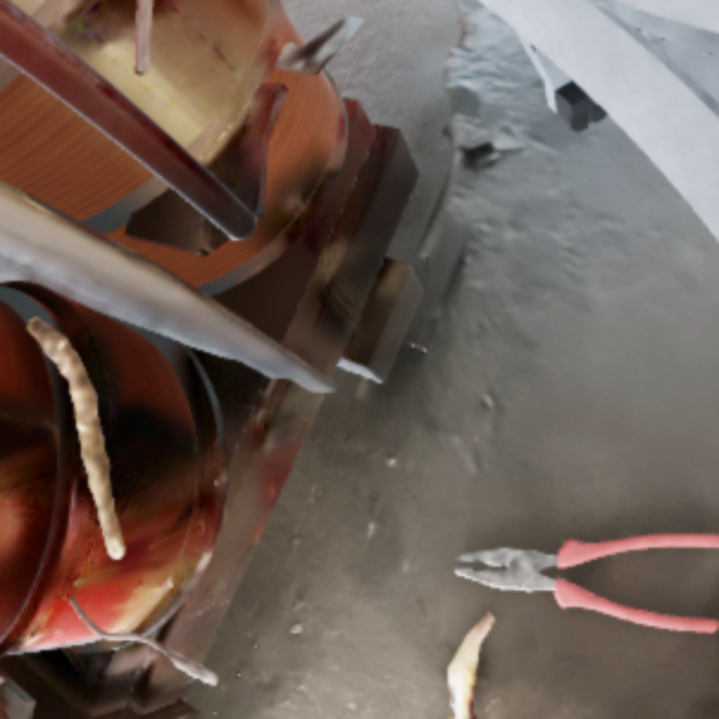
Next: the spot at (79, 558) or the spot at (520, 8), which is closer to the camera?
The spot at (520, 8)
Next: the red handled pliers near (532, 579) or the spot at (241, 144), which is closer to the camera?
The spot at (241, 144)
Next: the spot at (351, 222) or the spot at (501, 8), which is closer to the camera?
The spot at (501, 8)
